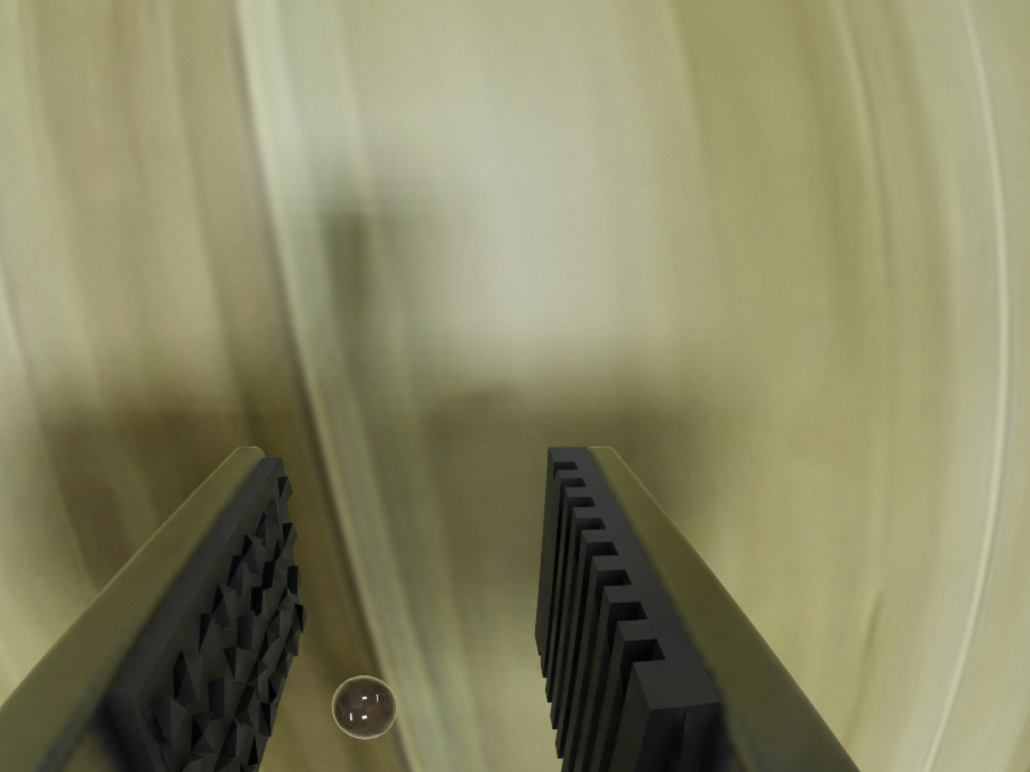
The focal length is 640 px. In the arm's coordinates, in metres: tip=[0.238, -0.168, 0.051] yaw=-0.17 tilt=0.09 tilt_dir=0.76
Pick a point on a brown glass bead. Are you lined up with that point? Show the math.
Brown glass bead: pixel (357, 697)
Going straight down, the gripper lands at: (418, 420)
Error right in the picture ≈ -0.015 m
Error up in the picture ≈ -0.057 m
Picture right, in the arm's axes = (cos(yaw), sin(yaw)) = (cos(-0.17), sin(-0.17)) = (0.986, -0.169)
Picture up, in the arm's axes = (-sin(yaw), cos(yaw)) = (0.169, 0.986)
Move = error right × picture right + error up × picture up = -0.015 × (0.986, -0.169) + (-0.057) × (0.169, 0.986) = (-0.024, -0.054) m
Goal = tip + move = (0.238, -0.168) + (-0.024, -0.054) = (0.214, -0.222) m
Length of the move = √((-0.024)² + (-0.054)²) = 0.059 m
Lined up (within 0.02 m)? 0.059 ≥ 0.02, so no
